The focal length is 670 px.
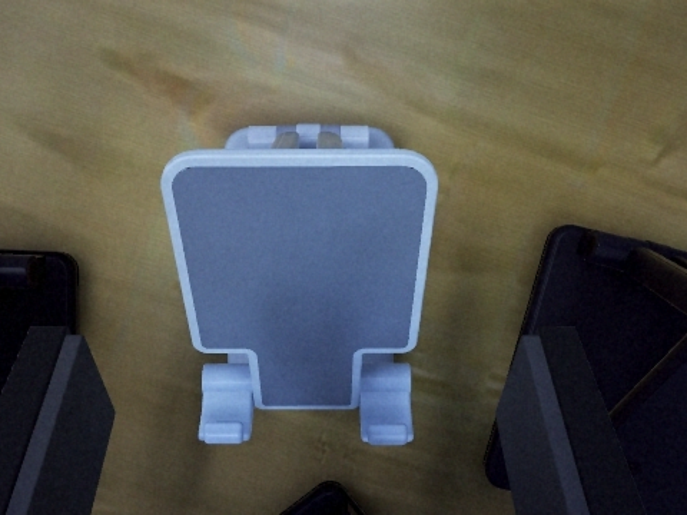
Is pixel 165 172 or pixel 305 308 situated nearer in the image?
pixel 165 172

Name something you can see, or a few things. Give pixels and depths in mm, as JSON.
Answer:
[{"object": "white phone stand", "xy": [308, 228], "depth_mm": 164}]

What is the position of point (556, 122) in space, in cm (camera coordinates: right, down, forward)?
(8.4, -5.3, 26.9)

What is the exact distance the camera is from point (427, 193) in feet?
0.52

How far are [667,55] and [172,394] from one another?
24.0 cm

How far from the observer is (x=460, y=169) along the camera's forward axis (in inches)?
10.63

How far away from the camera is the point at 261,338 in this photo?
0.625 feet

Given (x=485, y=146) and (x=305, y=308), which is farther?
(x=485, y=146)

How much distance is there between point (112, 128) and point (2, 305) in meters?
0.08

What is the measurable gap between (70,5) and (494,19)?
6.49 inches

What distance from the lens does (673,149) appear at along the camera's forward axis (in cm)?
27.2

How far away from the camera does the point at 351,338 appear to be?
19.1 centimetres

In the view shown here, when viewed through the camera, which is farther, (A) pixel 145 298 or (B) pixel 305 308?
(A) pixel 145 298

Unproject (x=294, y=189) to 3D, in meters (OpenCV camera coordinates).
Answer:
(-0.011, -0.016, 0.156)

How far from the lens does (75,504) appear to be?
0.12m

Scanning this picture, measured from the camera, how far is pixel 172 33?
261mm

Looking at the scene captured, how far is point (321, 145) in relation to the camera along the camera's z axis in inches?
8.13

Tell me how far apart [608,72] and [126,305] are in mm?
213
